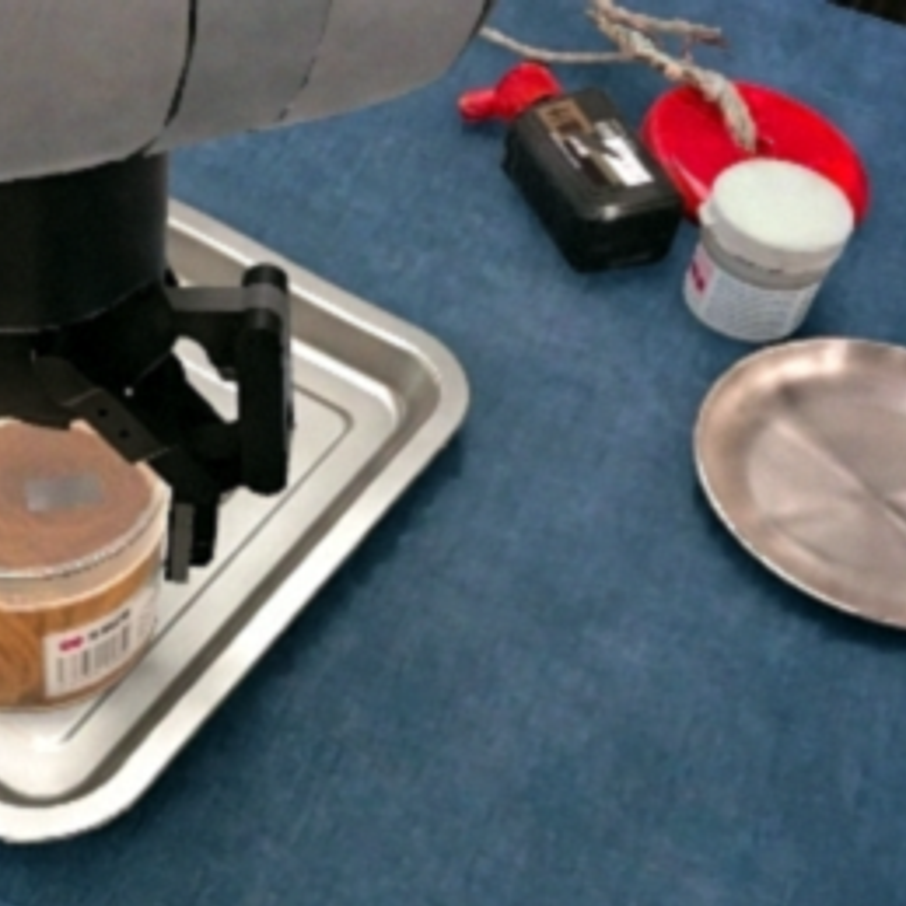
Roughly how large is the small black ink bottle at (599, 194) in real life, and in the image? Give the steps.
Real size ≈ 8.1 cm
Endpoints: (532, 105), (652, 265)
Size in pixels = √((652 - 532)² + (265 - 105)²) = 200 px
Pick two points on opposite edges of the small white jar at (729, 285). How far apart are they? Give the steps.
Real size ≈ 4.7 cm
Endpoints: (685, 273), (807, 308)
Size in pixels = √((807 - 685)² + (308 - 273)²) = 127 px
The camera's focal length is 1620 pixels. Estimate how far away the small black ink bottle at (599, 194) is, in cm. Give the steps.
Depth = focal length · real size / size in pixels = 1620 · 8.1 / 200 = 65.6 cm
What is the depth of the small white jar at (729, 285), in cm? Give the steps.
Depth = focal length · real size / size in pixels = 1620 · 4.7 / 127 = 60.0 cm
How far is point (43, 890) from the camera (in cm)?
45.6
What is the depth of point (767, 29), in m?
0.757
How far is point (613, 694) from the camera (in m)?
0.516
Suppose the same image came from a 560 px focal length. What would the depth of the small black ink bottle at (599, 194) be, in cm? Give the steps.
Depth = focal length · real size / size in pixels = 560 · 8.1 / 200 = 22.7 cm
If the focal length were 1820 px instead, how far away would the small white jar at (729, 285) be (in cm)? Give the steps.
Depth = focal length · real size / size in pixels = 1820 · 4.7 / 127 = 67.4 cm
